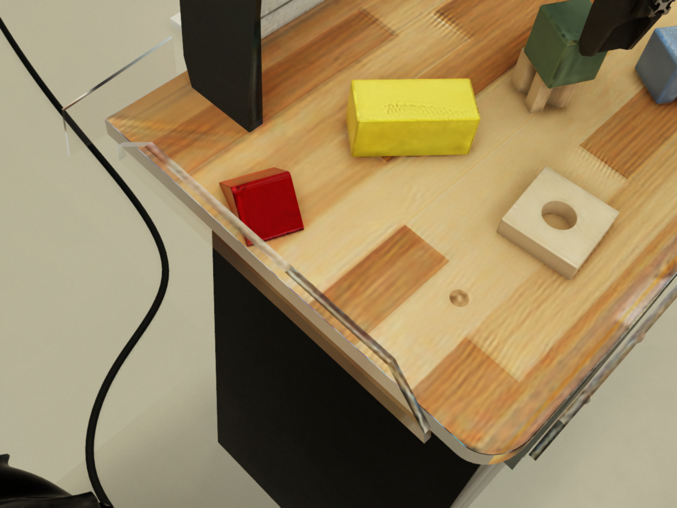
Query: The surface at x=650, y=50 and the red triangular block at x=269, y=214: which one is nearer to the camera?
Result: red triangular block at x=269, y=214
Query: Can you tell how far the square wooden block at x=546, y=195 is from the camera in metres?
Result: 0.394
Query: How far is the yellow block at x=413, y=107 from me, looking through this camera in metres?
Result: 0.396
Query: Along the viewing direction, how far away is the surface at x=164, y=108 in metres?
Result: 0.418
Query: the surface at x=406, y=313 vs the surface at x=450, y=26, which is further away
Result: surface at x=450, y=26
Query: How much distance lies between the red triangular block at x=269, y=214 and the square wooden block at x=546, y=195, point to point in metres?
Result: 0.134
